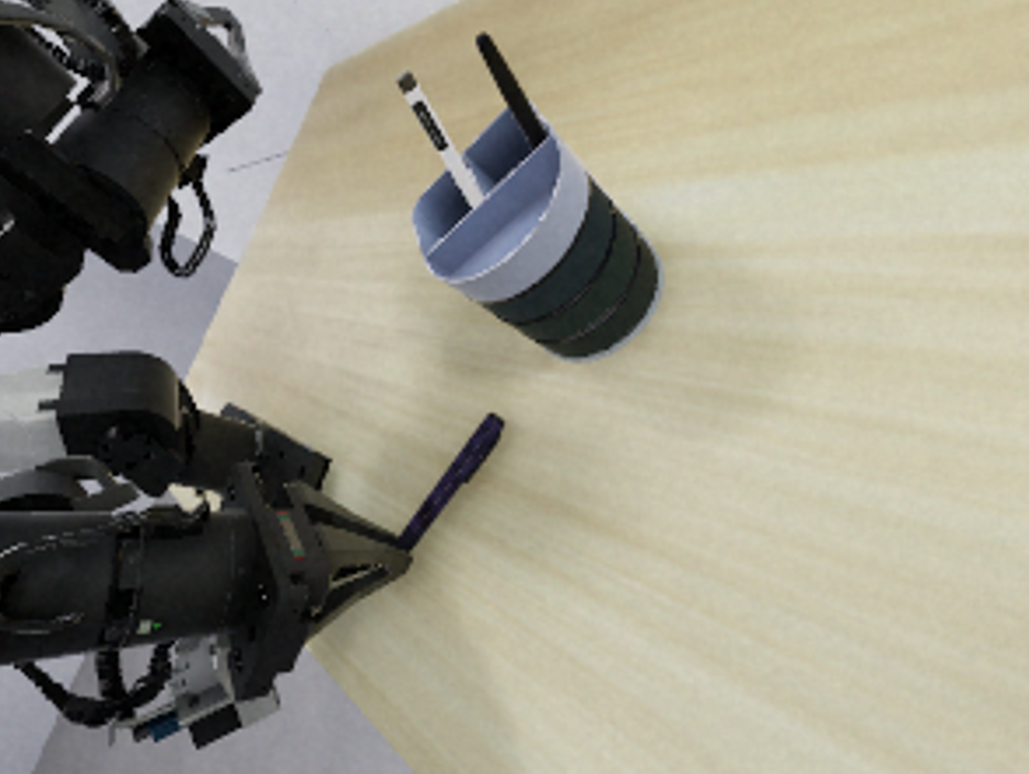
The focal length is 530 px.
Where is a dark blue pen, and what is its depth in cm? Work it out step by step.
Position in the image: (435, 502)
Opposite edges: (402, 549), (501, 417)
Apparent size = √((501 - 402)² + (549 - 417)²) = 165 px
True size ≈ 10.1 cm
Depth = focal length × true size / apparent size = 530 × 10.1 / 165 = 32.4 cm
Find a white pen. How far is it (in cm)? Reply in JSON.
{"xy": [414, 96], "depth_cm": 23.3}
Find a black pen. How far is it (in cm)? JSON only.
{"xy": [533, 134], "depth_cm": 22.2}
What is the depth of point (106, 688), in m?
0.26
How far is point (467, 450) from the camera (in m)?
0.31
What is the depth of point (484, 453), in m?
0.31
